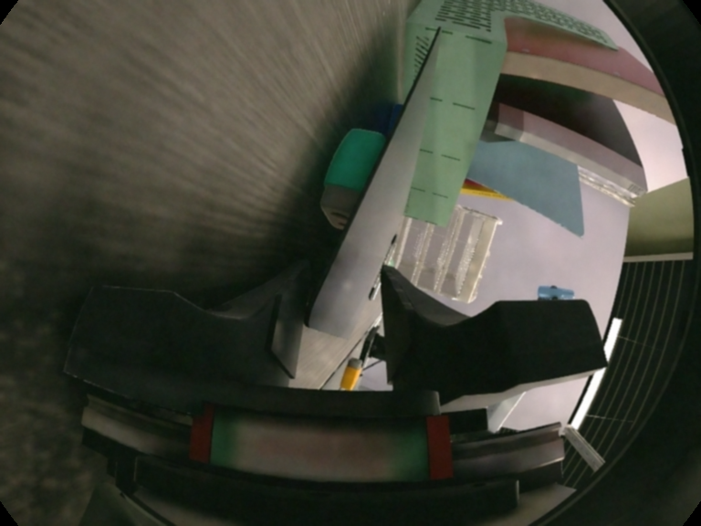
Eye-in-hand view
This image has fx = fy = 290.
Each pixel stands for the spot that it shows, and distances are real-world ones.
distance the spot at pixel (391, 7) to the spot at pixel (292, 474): 24.0 centimeters
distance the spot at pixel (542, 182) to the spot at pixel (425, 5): 31.6 centimeters
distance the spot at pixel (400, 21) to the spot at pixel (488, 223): 57.6 centimeters
